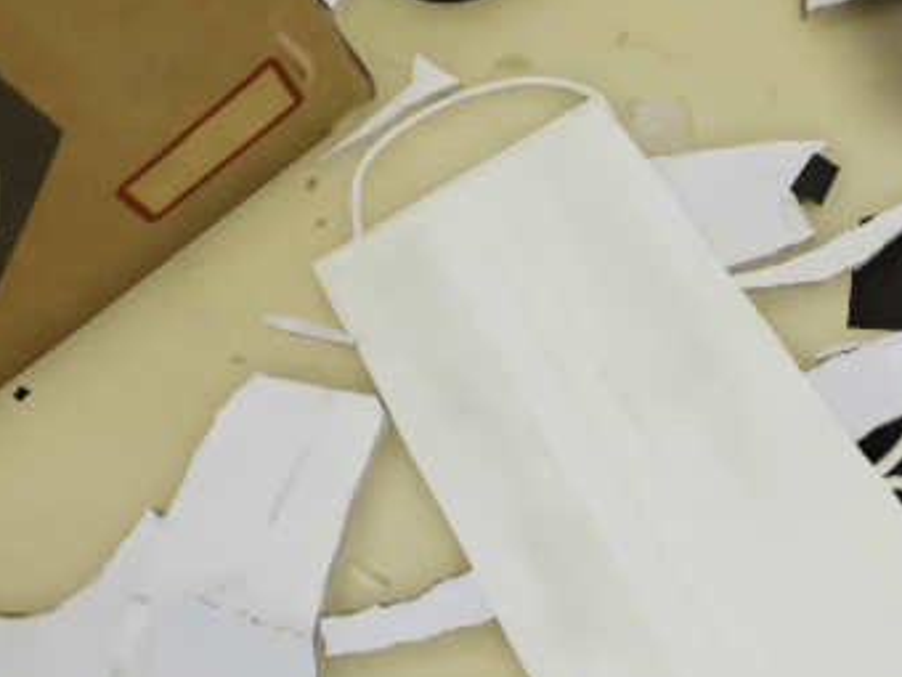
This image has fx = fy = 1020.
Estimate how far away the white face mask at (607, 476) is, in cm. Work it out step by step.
True size ≈ 9.2 cm
Edge pixels: (464, 552), (802, 374)
Size in the image = √((802 - 464)² + (552 - 374)²) = 382 px
Distance from the camera = focal length · true size / size in the image = 1020 · 9.2 / 382 = 24.6 cm
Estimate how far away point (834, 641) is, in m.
0.220
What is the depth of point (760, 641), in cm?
22.2
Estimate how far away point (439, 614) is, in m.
0.239
